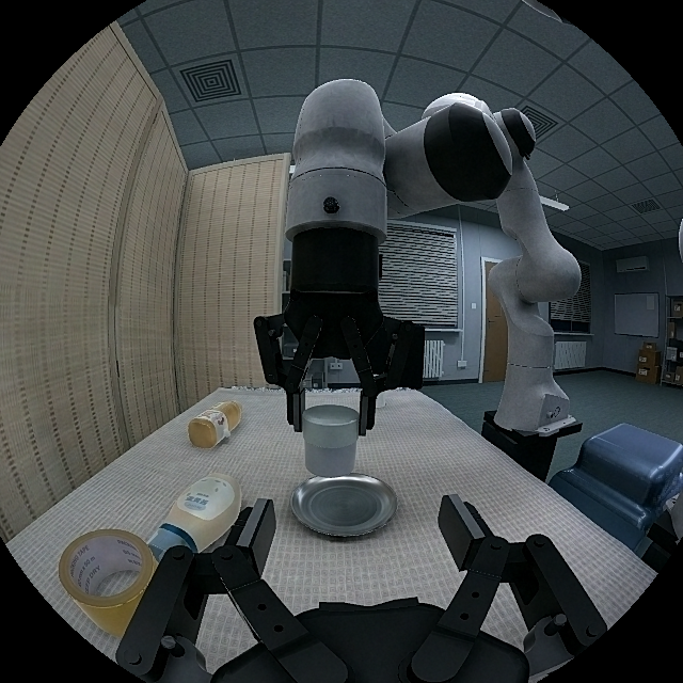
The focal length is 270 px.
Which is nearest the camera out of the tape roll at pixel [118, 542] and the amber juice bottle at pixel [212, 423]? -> tape roll
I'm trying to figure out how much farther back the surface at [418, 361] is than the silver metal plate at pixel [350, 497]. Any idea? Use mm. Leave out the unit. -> 1445
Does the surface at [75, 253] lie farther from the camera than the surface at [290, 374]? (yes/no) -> yes
